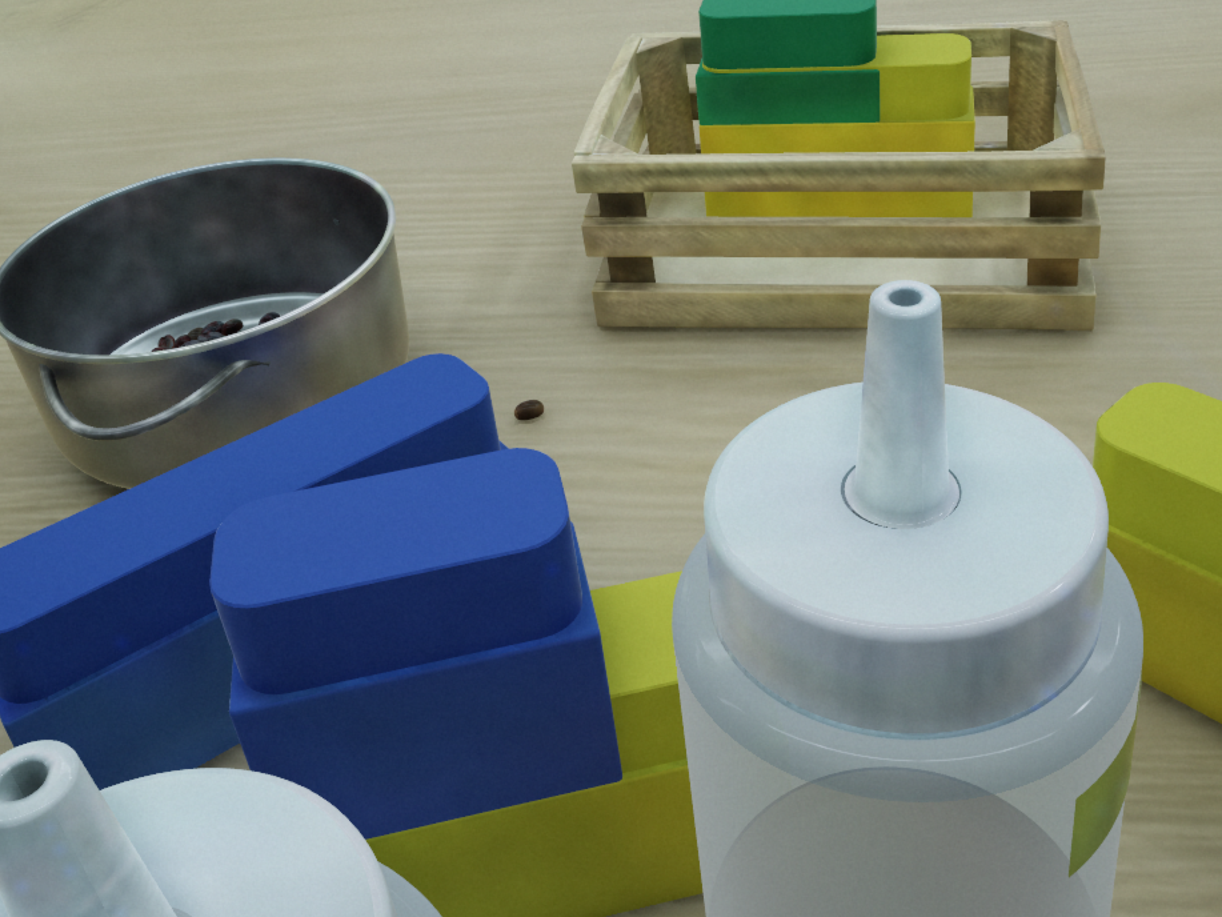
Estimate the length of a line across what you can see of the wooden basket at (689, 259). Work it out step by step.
True span ≈ 15.7 cm
Edge pixels: (573, 171), (1104, 175)
Span in pixels = √((1104 − 573)² + (175 − 171)²) = 531 px
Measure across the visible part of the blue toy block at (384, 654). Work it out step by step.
True span ≈ 6.3 cm
Edge pixels: (230, 685), (595, 612)
Span in pixels = √((595 − 230)² + (685 − 612)²) = 372 px
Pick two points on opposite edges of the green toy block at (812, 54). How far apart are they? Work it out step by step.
True span ≈ 5.9 cm
Edge pixels: (702, 57), (875, 53)
Span in pixels = √((875 − 702)² + (57 − 53)²) = 173 px
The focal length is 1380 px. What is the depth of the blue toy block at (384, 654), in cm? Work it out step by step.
Distance = focal length × true span / span in pixels = 1380 × 6.3 / 372 = 23.4 cm
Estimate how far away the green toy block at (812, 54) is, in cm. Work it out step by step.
Distance = focal length × true span / span in pixels = 1380 × 5.9 / 173 = 47.1 cm
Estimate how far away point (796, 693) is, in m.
0.13
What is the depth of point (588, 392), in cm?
42.6
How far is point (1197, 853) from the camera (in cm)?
27.0
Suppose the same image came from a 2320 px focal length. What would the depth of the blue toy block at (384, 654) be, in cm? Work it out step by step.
Distance = focal length × true span / span in pixels = 2320 × 6.3 / 372 = 39.3 cm
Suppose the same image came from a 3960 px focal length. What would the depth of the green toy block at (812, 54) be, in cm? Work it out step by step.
Distance = focal length × true span / span in pixels = 3960 × 5.9 / 173 = 135.1 cm
